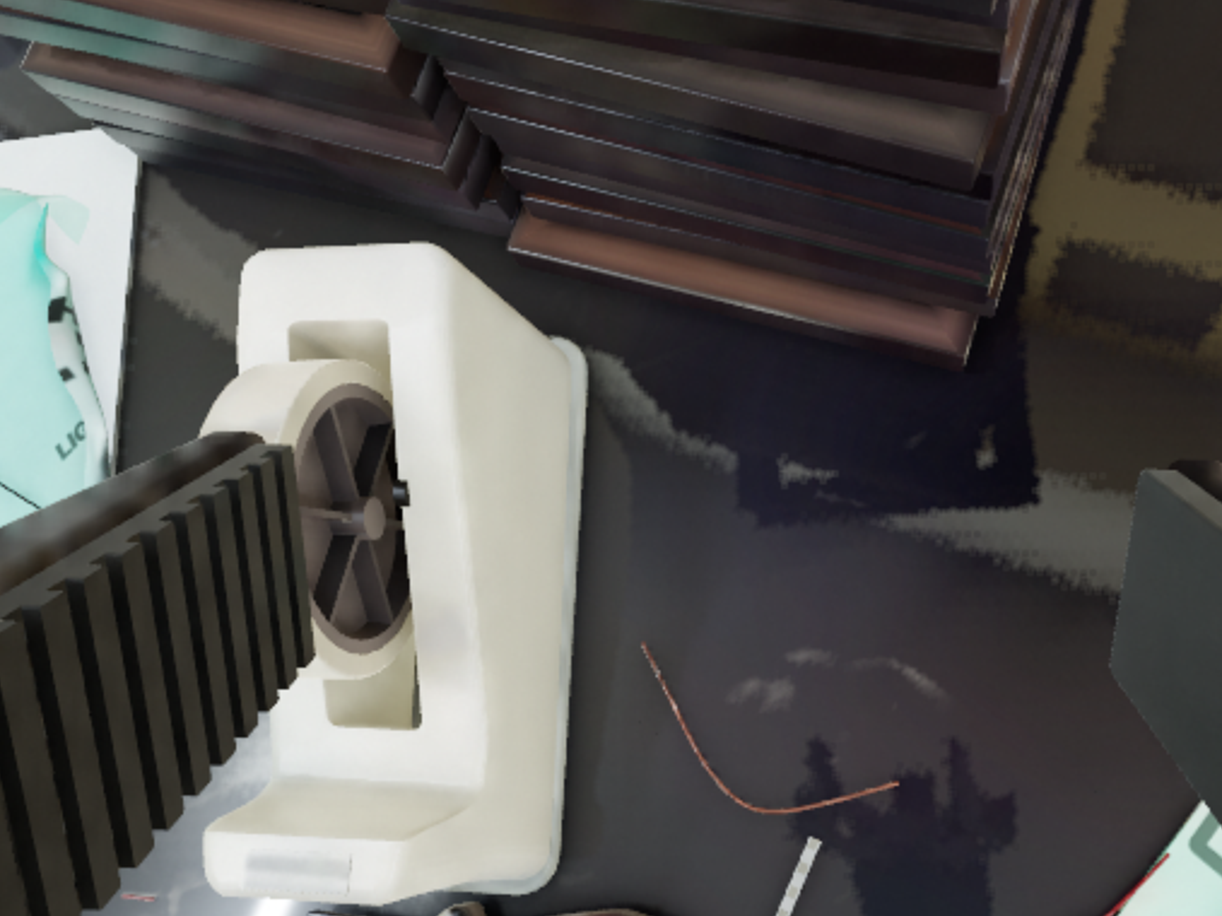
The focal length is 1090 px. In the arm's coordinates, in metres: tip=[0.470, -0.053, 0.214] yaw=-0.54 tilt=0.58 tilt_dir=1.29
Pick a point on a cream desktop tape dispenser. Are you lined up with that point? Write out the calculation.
Cream desktop tape dispenser: pixel (398, 748)
Going straight down, the gripper lands at: (855, 706)
Gap right in the picture ≈ -0.131 m
Gap up in the picture ≈ -0.018 m
Picture right, in the arm's axes = (cos(yaw), sin(yaw)) = (cos(-0.54), sin(-0.54)) = (0.858, -0.514)
Picture up, in the arm's axes = (-sin(yaw), cos(yaw)) = (0.514, 0.858)
Move = gap right × picture right + gap up × picture up = -0.131 × (0.858, -0.514) + (-0.018) × (0.514, 0.858) = (-0.122, 0.052) m
Target = tip + move = (0.470, -0.053) + (-0.122, 0.052) = (0.348, -0.001) m
Distance to move = √((-0.122)² + 0.052²) = 0.133 m
Lined up (within 0.02 m)? 0.133 ≥ 0.02, so no
